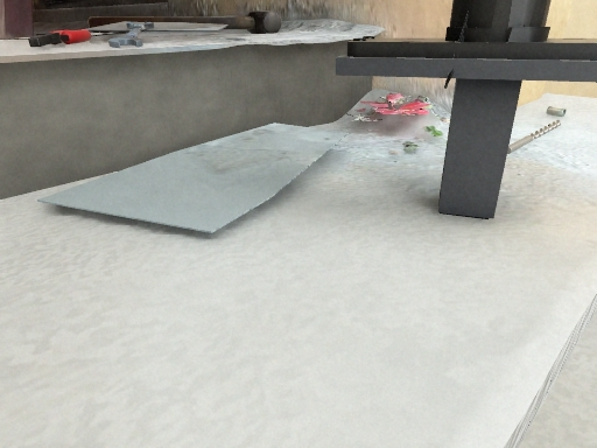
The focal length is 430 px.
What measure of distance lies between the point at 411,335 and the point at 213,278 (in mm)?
121

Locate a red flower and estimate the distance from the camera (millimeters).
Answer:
[405, 109], 610 millimeters

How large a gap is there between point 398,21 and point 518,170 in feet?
1.170

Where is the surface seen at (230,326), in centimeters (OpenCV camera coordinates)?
(-3.6, 5.3, 22.2)

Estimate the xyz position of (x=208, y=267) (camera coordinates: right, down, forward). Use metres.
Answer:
(-0.058, 0.028, 0.274)

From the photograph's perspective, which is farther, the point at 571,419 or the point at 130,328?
the point at 571,419

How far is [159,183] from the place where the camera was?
379 mm

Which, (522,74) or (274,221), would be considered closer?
(522,74)

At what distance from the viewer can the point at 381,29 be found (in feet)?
2.237

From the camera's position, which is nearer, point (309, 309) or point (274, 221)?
point (309, 309)

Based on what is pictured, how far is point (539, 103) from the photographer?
30.71 inches

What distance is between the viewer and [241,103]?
548 millimetres

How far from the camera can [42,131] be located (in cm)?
39.5

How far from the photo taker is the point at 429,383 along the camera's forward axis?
0.186 meters

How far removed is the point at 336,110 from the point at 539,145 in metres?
0.299

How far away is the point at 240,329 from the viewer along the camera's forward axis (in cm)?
21.9

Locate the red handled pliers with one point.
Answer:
(79, 39)

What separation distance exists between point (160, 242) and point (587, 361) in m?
0.440

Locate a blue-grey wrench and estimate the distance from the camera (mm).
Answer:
[128, 39], 456 mm

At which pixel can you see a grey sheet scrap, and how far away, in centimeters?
[217, 27], 60.4 centimeters

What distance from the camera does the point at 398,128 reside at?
617 mm
